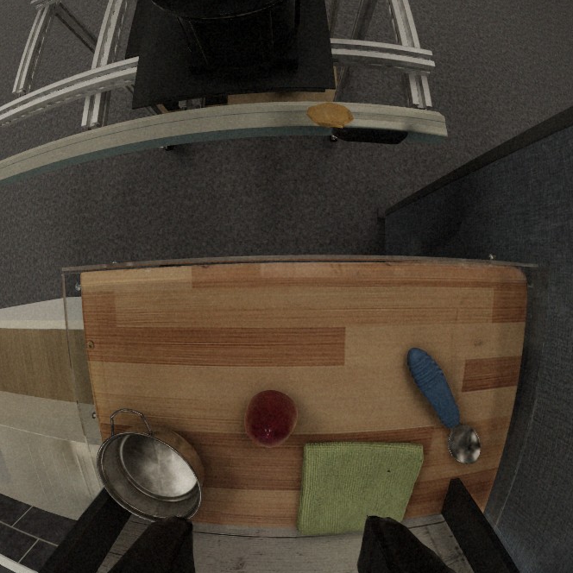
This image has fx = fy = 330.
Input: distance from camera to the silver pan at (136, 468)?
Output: 0.255 metres.
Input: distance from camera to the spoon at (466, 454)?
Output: 0.249 metres.
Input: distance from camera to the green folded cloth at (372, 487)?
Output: 0.248 metres.
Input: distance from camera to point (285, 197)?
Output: 0.835 metres.
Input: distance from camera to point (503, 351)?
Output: 0.249 metres.
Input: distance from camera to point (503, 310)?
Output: 0.247 metres.
